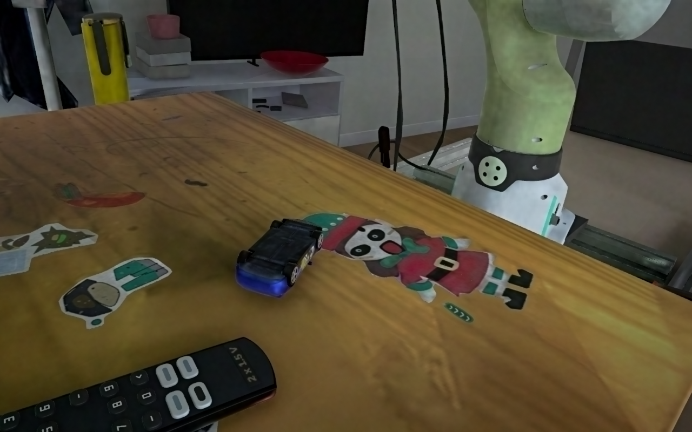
**Question:** Any idea how far the toy car seen at (273,263) is from the pink container seen at (159,27)?
**Answer:** roughly 208.1 cm

**Question:** Any idea how far the barrier post seen at (109,56) is from pixel (102,53)?
**Answer:** roughly 1.2 cm

**Question:** Any idea how far pixel (131,213) is from pixel (151,43)?
**Answer:** roughly 193.4 cm

**Question:** Any idea how far pixel (23,150) is from pixel (150,411)?
**Answer:** roughly 35.2 cm

**Question:** Any idea how far pixel (493,105) is from pixel (601,24)?
**Answer:** roughly 15.1 cm

